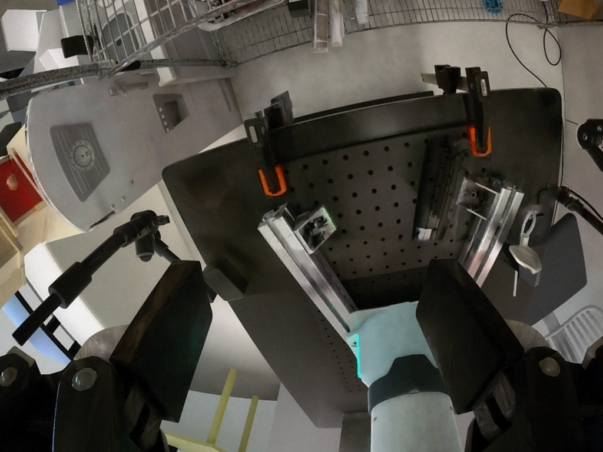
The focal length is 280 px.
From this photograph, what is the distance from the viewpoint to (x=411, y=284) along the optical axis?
0.412m

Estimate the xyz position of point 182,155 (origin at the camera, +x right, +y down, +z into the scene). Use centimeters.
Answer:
(-30.6, -18.2, 65.0)

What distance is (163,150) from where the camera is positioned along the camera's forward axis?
57.6cm

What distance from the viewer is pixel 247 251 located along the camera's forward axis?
1.418 ft

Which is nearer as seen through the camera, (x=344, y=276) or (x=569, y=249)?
(x=344, y=276)

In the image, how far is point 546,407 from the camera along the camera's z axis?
23 millimetres

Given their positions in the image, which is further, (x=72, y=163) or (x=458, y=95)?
(x=72, y=163)

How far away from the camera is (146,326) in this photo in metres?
0.046

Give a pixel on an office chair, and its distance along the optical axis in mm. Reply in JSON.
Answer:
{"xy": [567, 256], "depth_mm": 654}

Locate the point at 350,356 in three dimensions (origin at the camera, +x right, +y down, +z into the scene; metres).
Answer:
(0.103, 0.274, 0.532)

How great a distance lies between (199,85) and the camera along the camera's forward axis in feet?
2.459

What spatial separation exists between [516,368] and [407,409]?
29.8 centimetres

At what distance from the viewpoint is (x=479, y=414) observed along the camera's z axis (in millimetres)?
41

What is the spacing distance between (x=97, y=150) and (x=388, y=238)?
0.507m

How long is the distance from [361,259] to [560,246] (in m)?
0.819

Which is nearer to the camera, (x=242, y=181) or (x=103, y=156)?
(x=242, y=181)

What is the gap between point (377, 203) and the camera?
1.146 ft

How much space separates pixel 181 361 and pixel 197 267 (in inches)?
0.99
